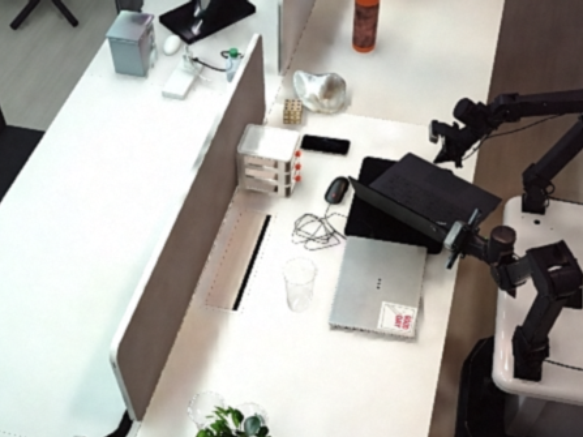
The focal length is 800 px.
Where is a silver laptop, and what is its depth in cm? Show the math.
Location: (388, 298)
Opposite edges: (338, 279), (421, 293)
Size in pixels = sqrt((421 - 338)^2 + (293 - 279)^2) = 84 px
Actual size ≈ 23.2 cm
Distance = focal length * actual size / size in pixels = 800 * 23.2 / 84 = 221.0 cm
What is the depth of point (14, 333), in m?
2.22
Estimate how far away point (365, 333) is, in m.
2.17
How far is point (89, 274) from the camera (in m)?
2.33
